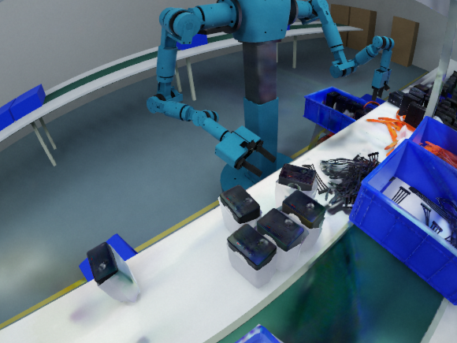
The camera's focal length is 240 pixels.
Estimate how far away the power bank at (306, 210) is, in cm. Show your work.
True span ≈ 11.6 cm
Edges: (286, 197), (322, 220)
Apparent span = √((322 − 286)² + (220 − 197)²) = 43 px
Depth = focal length × true span ÷ apparent span = 240 × 11.6 ÷ 43 = 64.7 cm
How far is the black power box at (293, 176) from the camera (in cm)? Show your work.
True span ≈ 10.5 cm
Edges: (279, 173), (314, 182)
Apparent span = √((314 − 279)² + (182 − 173)²) = 36 px
Depth = focal length × true span ÷ apparent span = 240 × 10.5 ÷ 36 = 70.0 cm
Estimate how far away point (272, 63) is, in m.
1.06
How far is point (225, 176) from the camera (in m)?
1.60
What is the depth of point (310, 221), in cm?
57.5
